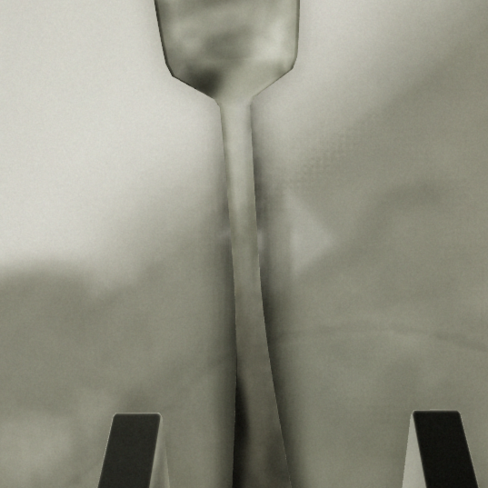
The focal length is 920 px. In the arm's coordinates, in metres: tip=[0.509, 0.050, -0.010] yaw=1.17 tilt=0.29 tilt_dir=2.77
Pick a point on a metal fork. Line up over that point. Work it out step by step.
Metal fork: at (252, 43)
Spot straight below the gripper: (286, 355)
Gap right in the picture ≈ -0.006 m
Gap up in the picture ≈ 0.060 m
Picture right, in the arm's axes = (cos(yaw), sin(yaw)) = (cos(1.17), sin(1.17)) = (0.390, 0.921)
Picture up, in the arm's axes = (-sin(yaw), cos(yaw)) = (-0.921, 0.390)
Move = gap right * picture right + gap up * picture up = -0.006 * (0.390, 0.921) + 0.060 * (-0.921, 0.390) = (-0.058, 0.018) m
Goal = tip + move = (0.509, 0.050) + (-0.058, 0.018) = (0.451, 0.068) m
Length of the move = sqrt((-0.058)^2 + 0.018^2) = 0.061 m
Lined up before the move (within 0.02 m)? 0.061 >= 0.02, so no
